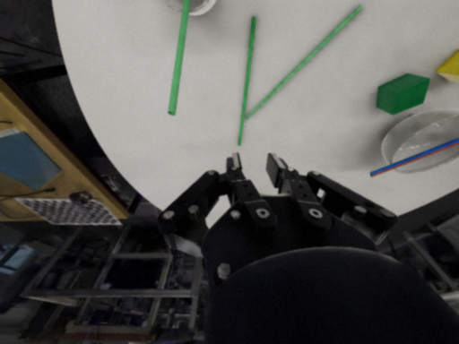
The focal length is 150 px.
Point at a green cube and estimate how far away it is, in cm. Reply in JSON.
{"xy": [400, 92], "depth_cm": 28.2}
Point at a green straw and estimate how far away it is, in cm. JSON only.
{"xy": [246, 82], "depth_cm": 31.0}
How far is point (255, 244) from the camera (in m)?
0.068
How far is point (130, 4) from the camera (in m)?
0.244
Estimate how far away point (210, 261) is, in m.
0.062
